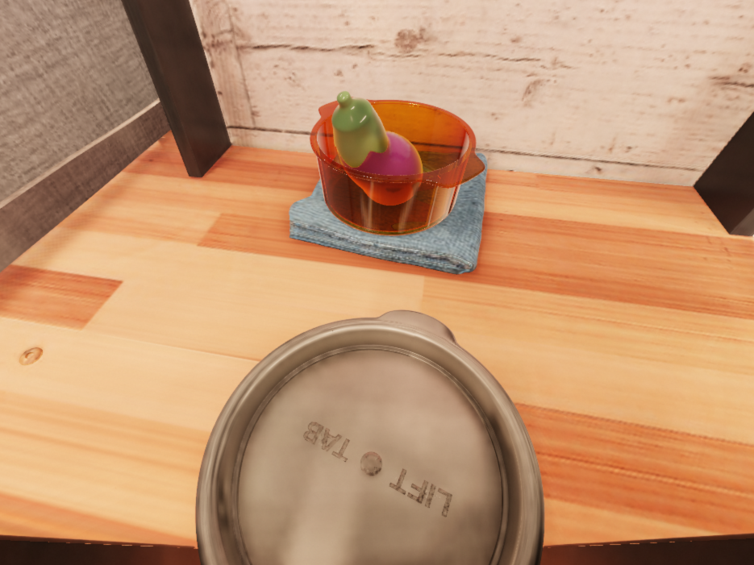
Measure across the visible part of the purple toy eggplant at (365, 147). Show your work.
Actual size ≈ 2.3 cm
Edge pixels: (347, 166), (384, 129)
Size in the image = sqrt((384 - 347)^2 + (166 - 129)^2) = 52 px
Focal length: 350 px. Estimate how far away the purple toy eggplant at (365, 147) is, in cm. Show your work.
Distance = focal length * actual size / size in the image = 350 * 2.3 / 52 = 15.5 cm
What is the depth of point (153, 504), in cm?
11.2
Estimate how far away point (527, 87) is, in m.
0.203
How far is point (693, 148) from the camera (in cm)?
21.3
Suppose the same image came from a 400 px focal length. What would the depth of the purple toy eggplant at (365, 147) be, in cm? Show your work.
Distance = focal length * actual size / size in the image = 400 * 2.3 / 52 = 17.7 cm
